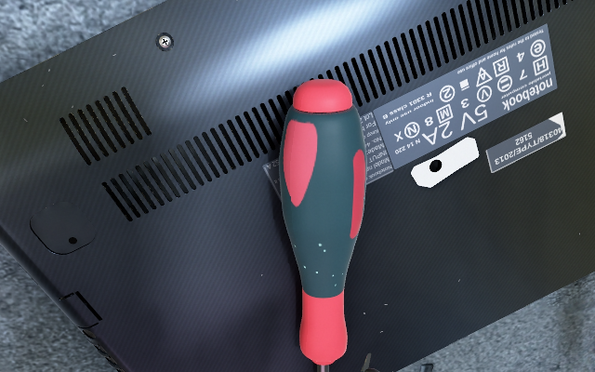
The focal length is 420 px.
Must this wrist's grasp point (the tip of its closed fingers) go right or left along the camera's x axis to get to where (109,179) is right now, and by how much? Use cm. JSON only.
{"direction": "left", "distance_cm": 5.9}

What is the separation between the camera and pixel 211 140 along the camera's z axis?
141 millimetres

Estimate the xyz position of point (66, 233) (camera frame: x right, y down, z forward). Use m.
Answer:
(-0.080, 0.017, 0.144)

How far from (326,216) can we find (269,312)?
2.49 inches

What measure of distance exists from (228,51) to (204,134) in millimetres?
29

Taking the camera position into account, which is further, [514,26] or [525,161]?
[525,161]

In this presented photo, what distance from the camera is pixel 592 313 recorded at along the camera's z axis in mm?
243

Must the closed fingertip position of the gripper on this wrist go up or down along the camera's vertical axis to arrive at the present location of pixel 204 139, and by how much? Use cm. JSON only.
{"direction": "up", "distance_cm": 6.3}

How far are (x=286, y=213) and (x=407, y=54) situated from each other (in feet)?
0.230

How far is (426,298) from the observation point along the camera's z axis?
0.612 feet

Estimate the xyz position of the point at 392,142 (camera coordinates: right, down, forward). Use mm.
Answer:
(35, -16, 155)

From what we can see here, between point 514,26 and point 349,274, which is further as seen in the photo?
point 349,274

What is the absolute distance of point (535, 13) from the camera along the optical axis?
14.7cm

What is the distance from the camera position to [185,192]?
149 millimetres

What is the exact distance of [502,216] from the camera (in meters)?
0.178

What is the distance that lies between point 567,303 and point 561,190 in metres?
0.095

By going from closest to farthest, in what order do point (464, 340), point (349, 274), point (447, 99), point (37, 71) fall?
point (37, 71) → point (447, 99) → point (349, 274) → point (464, 340)

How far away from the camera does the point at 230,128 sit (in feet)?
0.463

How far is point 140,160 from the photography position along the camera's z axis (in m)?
0.139

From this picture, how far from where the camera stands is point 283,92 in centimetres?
14.0

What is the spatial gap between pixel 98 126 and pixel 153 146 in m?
0.018

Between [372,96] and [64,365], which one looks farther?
[64,365]

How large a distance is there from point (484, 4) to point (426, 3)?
0.024 metres

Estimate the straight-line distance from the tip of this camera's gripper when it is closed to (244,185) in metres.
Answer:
0.073

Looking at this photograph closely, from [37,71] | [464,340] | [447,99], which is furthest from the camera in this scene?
[464,340]

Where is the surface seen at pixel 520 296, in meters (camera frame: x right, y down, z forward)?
(0.105, 0.052, 0.197)

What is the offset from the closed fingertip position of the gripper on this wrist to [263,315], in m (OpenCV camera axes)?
(-0.010, 0.006, 0.077)
